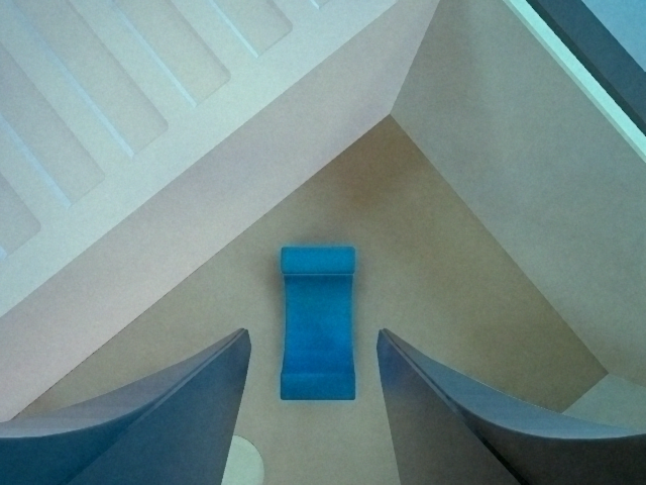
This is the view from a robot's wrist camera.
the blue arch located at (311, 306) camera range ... 158 mm
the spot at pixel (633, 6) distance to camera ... 637 mm
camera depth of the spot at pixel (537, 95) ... 92 mm
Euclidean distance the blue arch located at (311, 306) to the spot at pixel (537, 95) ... 111 mm
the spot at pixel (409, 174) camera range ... 172 mm
